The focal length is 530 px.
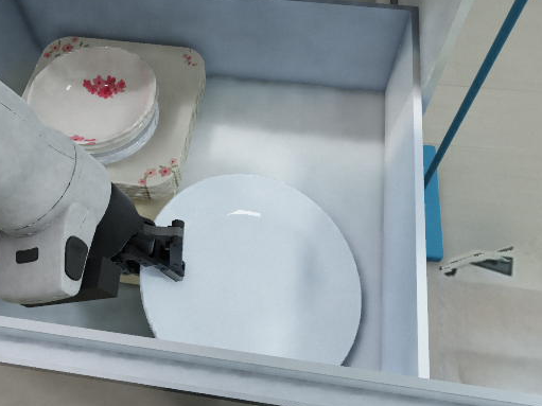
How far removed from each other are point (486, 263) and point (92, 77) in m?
0.922

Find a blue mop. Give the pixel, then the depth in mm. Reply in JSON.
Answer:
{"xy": [432, 221], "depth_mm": 1216}

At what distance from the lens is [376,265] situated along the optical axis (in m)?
0.672

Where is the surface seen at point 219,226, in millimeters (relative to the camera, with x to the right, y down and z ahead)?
(-62, 27, 629)

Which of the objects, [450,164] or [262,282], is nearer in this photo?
[262,282]

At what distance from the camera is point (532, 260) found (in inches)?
47.72

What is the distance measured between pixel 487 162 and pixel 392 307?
0.875 meters

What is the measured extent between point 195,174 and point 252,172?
0.079 m

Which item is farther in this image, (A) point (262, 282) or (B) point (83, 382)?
(A) point (262, 282)

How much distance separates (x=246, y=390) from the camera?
0.293 m

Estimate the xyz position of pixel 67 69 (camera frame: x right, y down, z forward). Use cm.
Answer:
(-27.0, -17.7, 68.6)

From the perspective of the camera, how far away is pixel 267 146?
0.756 metres

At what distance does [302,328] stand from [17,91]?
20.93 inches

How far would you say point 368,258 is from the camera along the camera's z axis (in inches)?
26.64

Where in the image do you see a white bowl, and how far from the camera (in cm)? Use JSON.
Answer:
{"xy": [103, 92], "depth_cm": 70.3}

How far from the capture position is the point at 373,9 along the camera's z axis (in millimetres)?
679

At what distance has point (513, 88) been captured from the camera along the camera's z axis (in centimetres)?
145.6

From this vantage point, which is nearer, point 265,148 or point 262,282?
point 262,282

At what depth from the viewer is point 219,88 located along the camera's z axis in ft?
2.646
